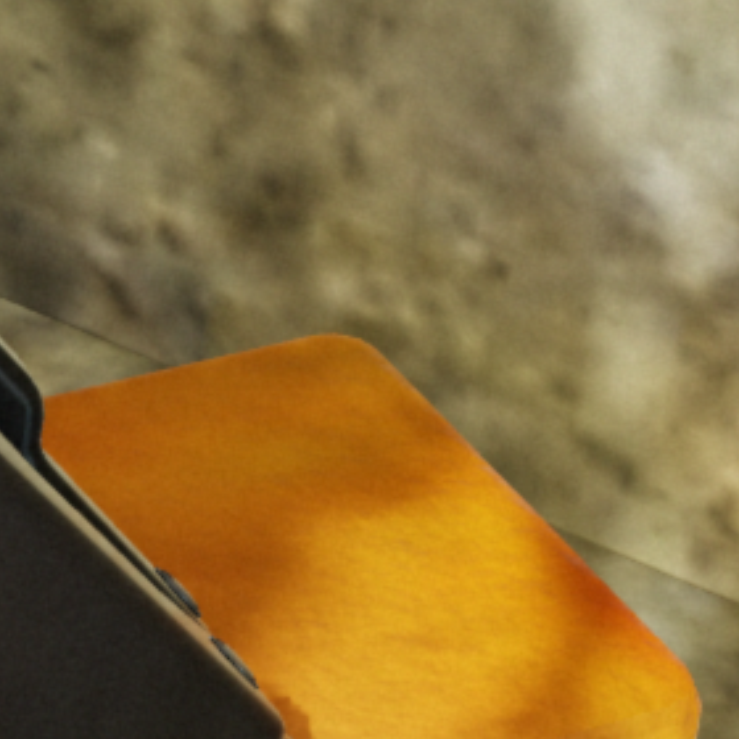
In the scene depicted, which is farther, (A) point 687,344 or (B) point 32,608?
(A) point 687,344

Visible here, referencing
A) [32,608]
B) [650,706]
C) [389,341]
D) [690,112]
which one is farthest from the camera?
[389,341]

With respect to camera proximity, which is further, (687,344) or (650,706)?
(687,344)

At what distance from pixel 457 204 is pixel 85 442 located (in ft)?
0.23

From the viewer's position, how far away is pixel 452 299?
52.1 centimetres

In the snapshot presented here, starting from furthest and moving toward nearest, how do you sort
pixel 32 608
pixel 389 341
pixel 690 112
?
pixel 389 341 > pixel 690 112 > pixel 32 608

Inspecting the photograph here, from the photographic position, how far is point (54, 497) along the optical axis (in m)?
0.35

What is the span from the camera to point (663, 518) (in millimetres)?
519

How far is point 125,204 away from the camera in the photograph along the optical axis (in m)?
0.54

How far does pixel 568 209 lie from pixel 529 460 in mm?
34

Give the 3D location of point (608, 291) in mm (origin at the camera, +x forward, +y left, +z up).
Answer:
(509, -27, 9)

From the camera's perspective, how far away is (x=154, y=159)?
535mm

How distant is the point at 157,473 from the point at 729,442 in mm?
81

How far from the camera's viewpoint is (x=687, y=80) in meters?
0.49

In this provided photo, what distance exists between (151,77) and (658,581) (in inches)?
3.25

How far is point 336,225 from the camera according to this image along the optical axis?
20.68 inches

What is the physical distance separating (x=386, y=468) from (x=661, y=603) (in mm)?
68

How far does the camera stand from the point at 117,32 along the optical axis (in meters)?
0.53

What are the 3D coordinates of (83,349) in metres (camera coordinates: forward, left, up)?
(0.552, 0.035, 0.002)

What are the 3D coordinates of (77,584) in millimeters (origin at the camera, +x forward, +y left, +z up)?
(348, 22, -16)

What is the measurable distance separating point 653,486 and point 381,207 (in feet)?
0.14

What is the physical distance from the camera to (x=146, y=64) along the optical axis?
0.53 metres
